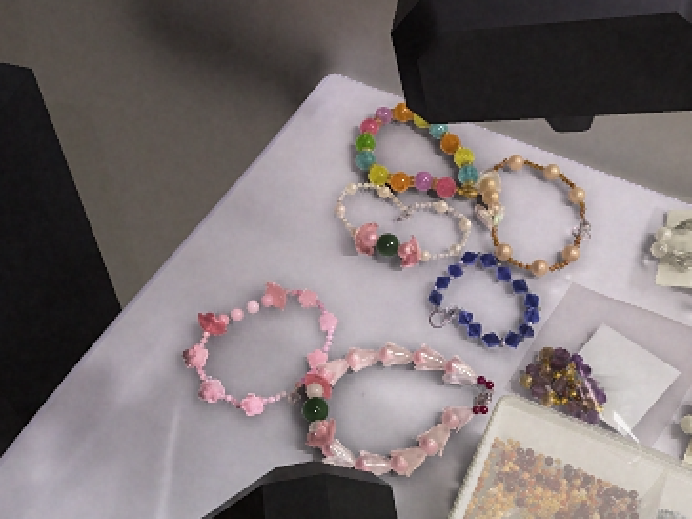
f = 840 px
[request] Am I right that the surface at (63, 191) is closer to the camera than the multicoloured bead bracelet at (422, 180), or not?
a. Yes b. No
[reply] b
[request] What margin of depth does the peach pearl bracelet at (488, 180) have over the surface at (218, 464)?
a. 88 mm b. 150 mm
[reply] a
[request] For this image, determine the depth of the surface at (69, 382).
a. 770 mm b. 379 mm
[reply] b
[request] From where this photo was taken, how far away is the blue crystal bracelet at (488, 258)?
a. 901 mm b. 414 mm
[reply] b
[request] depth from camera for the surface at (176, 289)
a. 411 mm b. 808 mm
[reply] a
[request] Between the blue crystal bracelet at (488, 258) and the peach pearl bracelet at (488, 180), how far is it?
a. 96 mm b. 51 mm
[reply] b
